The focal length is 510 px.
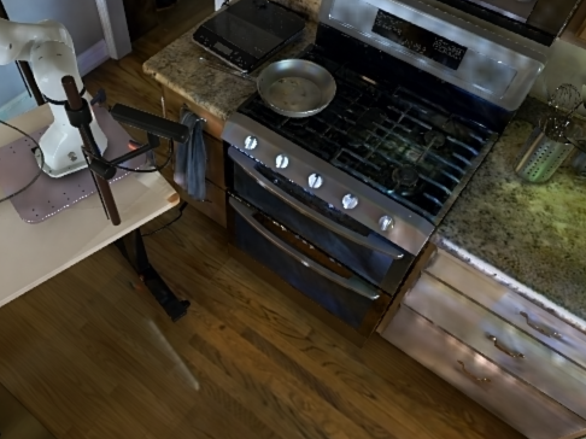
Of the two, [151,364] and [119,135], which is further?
[151,364]

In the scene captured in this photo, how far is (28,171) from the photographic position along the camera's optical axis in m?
1.512

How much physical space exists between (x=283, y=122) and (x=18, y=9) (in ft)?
5.777

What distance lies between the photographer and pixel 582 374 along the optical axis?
5.183 ft

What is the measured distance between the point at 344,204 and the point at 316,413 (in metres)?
0.983

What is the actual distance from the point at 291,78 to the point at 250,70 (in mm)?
150

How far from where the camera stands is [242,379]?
2137 mm

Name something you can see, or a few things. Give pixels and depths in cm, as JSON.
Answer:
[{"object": "oven door", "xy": [261, 244], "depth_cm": 211.6}, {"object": "silver frying pan", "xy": [311, 80], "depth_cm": 182.5}, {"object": "silver utensil holder", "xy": [523, 163], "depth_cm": 166.4}]

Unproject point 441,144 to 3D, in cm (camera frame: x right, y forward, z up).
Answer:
(49.3, 175.6, 25.2)

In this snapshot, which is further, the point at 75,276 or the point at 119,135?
the point at 75,276

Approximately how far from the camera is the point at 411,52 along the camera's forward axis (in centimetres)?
175.3

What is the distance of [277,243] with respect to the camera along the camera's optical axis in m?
1.896

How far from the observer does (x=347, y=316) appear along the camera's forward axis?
208.6 cm

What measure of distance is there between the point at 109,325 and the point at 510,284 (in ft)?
5.321

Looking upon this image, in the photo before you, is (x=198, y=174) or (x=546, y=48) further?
(x=198, y=174)

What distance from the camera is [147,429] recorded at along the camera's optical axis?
78.01 inches

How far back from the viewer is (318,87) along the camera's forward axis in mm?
1808

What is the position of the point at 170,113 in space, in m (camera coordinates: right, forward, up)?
(-0.490, 1.997, 0.421)
